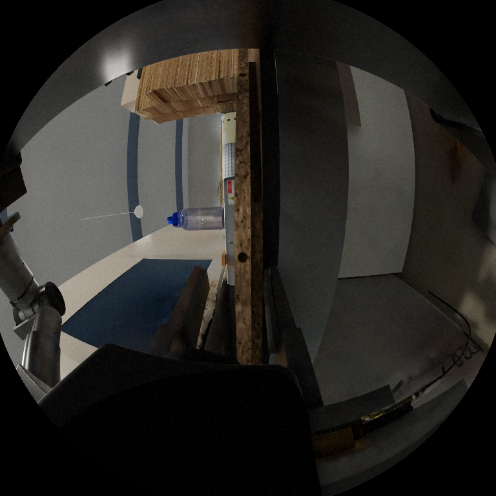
| delta to the spot at pixel [266, 55] (gripper frame) | 21 millimetres right / 154 millimetres up / 69 millimetres forward |
| the spot at pixel [252, 79] vertical offset from gripper line, end-effector frame | 149 millimetres up |
| horizontal and vertical TCP correction for the spot at pixel [262, 89] | 17 millimetres right / 116 millimetres up |
| approach-axis distance from the gripper tips to the spot at pixel [252, 79] | 113 millimetres |
| the spot at pixel [252, 79] horizontal offset from tool tip | 11 millimetres right |
